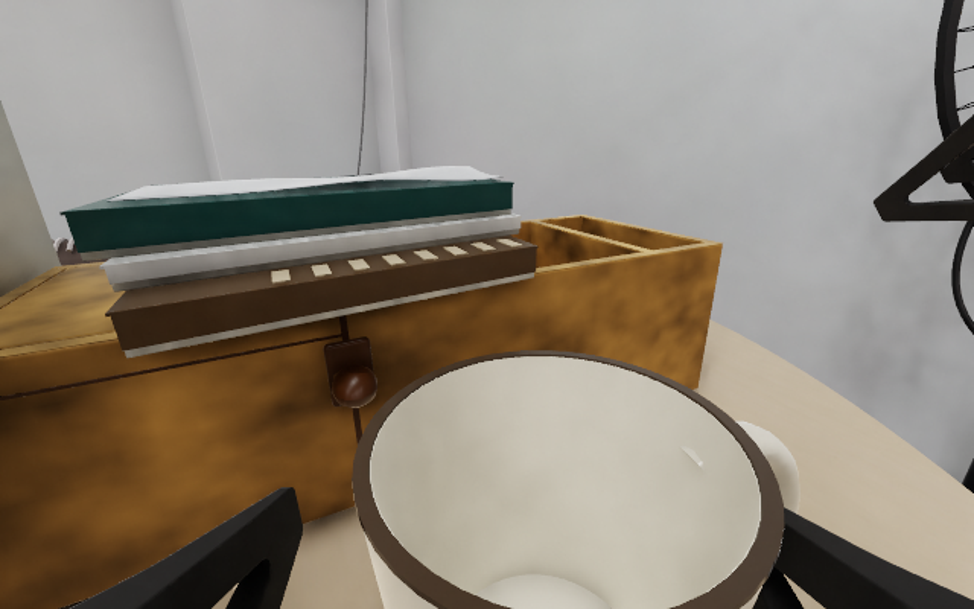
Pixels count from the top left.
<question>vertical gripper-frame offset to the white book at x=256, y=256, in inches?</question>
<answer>up: 1.9</answer>
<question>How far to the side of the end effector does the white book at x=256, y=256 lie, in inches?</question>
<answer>left: 3.1</answer>
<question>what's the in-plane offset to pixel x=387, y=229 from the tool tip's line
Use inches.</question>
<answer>left: 1.7, up: 2.0</answer>
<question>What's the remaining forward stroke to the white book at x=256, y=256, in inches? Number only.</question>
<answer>2.1</answer>
